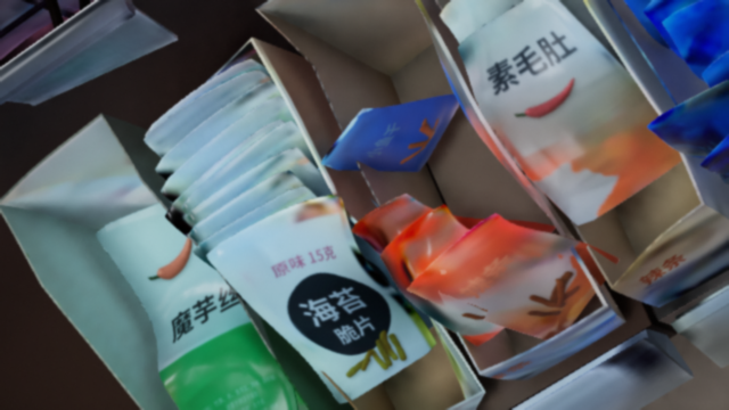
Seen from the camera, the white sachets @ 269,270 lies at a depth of 132 centimeters.
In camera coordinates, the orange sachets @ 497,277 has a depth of 128 centimeters.
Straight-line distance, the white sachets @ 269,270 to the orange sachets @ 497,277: 11 centimeters.
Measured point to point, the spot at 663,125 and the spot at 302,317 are 21 centimeters apart.
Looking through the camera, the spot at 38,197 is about 140 centimeters away.
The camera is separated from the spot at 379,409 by 139 centimeters.
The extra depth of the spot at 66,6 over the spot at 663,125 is 31 centimeters.
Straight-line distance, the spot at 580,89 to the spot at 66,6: 36 centimeters.
